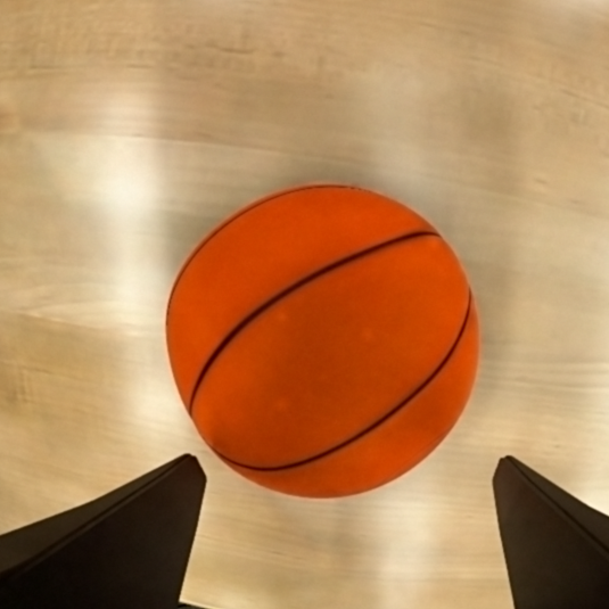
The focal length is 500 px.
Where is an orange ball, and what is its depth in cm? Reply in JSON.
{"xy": [337, 284], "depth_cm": 10.2}
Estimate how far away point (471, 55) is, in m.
0.153
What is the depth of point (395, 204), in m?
0.126
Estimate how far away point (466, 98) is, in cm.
15.8
